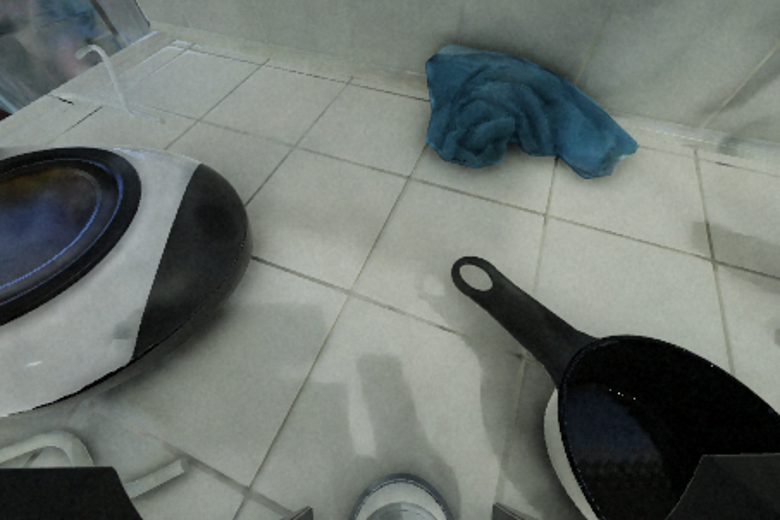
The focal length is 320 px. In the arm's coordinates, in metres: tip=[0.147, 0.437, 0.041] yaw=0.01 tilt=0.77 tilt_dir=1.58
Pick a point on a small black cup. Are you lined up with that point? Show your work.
Small black cup: pixel (641, 462)
Spot straight below the gripper: (402, 505)
Gap right in the picture ~ 0.117 m
Gap up in the picture ~ 0.015 m
Picture right, in the arm's axes = (cos(yaw), sin(yaw)) = (cos(0.01), sin(0.01)) = (1.000, 0.010)
Picture up, in the arm's axes = (-sin(yaw), cos(yaw)) = (-0.010, 1.000)
Move = gap right * picture right + gap up * picture up = 0.117 * (1.000, 0.010) + 0.015 * (-0.010, 1.000) = (0.117, 0.016) m
New position = tip + move = (0.147, 0.437) + (0.117, 0.016) = (0.264, 0.453) m
Length of the move = sqrt(0.117**2 + 0.016**2) = 0.118 m
Lined up (within 0.02 m)? 0.118 >= 0.02, so no
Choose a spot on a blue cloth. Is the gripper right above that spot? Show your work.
Blue cloth: pixel (579, 131)
Spot straight below the gripper: (402, 505)
Gap right in the picture ~ 0.152 m
Gap up in the picture ~ 0.239 m
Picture right, in the arm's axes = (cos(yaw), sin(yaw)) = (cos(0.01), sin(0.01)) = (1.000, 0.010)
Picture up, in the arm's axes = (-sin(yaw), cos(yaw)) = (-0.010, 1.000)
Move = gap right * picture right + gap up * picture up = 0.152 * (1.000, 0.010) + 0.239 * (-0.010, 1.000) = (0.150, 0.241) m
New position = tip + move = (0.147, 0.437) + (0.150, 0.241) = (0.297, 0.678) m
Length of the move = sqrt(0.150**2 + 0.241**2) = 0.284 m
Lined up (within 0.02 m)? 0.284 >= 0.02, so no
